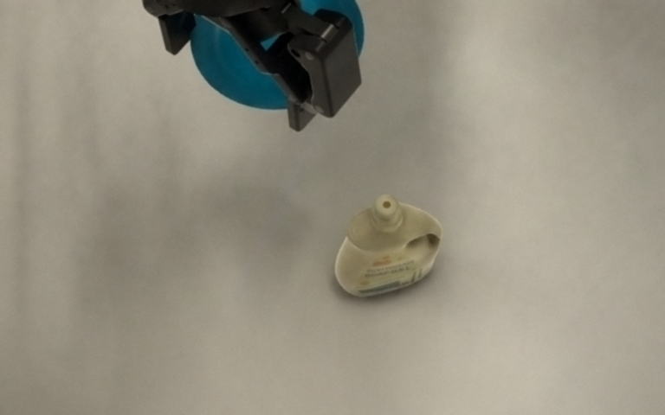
* **the spot at pixel 294,296 distance from viewpoint:** 92.4 centimeters.
* **spatial distance the spot at pixel 336,66 to the spot at pixel 294,296:** 21.9 centimeters.
* **the spot at pixel 245,275 distance from lens:** 93.1 centimeters.
* **distance the spot at pixel 287,233 to the spot at pixel 501,377:** 16.1 centimeters.
* **depth reading for the spot at pixel 287,233:** 94.4 centimeters.
